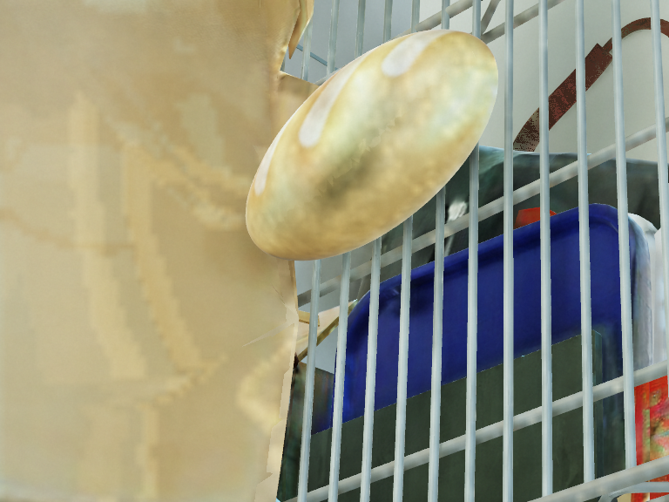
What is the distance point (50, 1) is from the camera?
89.2 centimetres

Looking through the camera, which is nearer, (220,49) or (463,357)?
(220,49)

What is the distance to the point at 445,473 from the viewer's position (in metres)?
1.291

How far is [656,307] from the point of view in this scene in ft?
4.143

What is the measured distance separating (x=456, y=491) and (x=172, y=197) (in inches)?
19.45

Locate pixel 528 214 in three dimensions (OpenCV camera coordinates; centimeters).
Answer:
(18.1, -3.4, 170.2)

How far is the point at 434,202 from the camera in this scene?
185.4 cm

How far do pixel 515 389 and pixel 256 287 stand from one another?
47.8cm

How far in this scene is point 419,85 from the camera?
748 mm

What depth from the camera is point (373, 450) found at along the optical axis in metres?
1.360

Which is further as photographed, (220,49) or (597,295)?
(597,295)

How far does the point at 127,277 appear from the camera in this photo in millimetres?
823

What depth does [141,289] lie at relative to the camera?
2.695 ft

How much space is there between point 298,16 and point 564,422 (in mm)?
408

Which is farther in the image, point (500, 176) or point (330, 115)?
point (500, 176)

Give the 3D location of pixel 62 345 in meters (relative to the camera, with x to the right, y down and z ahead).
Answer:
(-0.119, 0.041, 0.794)

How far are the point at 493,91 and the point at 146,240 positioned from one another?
182 mm
